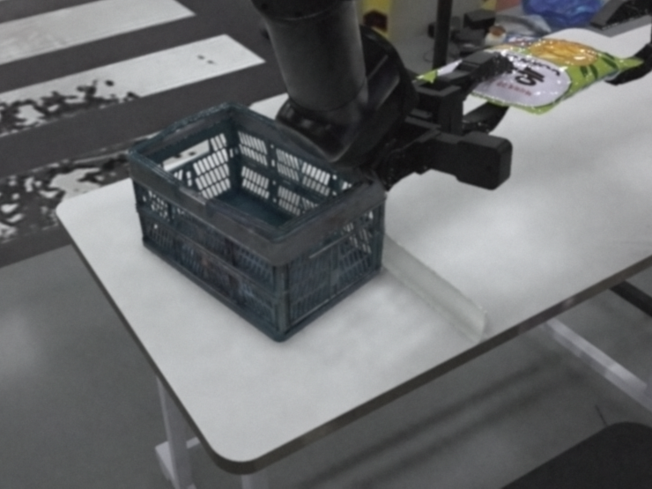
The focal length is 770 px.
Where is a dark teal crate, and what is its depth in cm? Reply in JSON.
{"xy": [233, 255], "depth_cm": 95.3}
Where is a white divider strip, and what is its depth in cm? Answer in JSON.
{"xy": [406, 264], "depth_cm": 102.1}
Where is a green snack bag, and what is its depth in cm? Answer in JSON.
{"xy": [544, 77], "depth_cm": 90.9}
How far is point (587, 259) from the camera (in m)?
1.037
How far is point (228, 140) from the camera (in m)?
1.166
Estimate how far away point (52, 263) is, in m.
2.358
